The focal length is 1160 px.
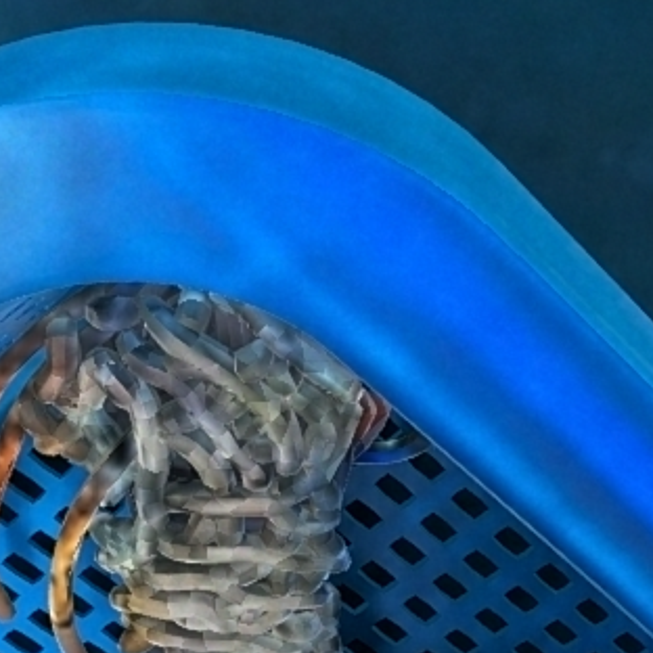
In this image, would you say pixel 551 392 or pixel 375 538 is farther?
pixel 375 538

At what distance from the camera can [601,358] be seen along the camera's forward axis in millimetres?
81

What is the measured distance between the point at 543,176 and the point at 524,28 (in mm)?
23

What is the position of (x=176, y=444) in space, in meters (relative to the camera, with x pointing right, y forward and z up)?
(-0.021, 0.162, -0.017)

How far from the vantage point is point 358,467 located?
20.0 cm

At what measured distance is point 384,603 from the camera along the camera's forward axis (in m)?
0.21

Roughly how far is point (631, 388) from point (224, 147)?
0.03 metres

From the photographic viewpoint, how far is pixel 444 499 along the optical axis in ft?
0.67

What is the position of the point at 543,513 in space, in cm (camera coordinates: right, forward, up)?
(1.6, 8.8, -1.4)

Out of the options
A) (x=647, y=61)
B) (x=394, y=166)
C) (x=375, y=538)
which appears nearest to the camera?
(x=394, y=166)

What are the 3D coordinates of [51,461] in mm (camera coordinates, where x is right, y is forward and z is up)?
(-49, 202, -24)

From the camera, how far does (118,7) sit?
167 millimetres

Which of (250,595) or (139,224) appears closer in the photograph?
(139,224)

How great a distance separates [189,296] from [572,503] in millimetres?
80

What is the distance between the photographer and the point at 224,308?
0.519 ft

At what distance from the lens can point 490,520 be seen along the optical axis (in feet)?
0.68

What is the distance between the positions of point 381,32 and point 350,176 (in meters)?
0.10

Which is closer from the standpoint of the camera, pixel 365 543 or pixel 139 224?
pixel 139 224

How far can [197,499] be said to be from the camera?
0.552 feet

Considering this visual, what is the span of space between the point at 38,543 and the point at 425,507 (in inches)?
2.81

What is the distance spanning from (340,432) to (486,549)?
5.6 centimetres

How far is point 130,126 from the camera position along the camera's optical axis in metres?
0.07

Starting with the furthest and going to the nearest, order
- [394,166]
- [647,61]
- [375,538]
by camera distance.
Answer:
[375,538]
[647,61]
[394,166]
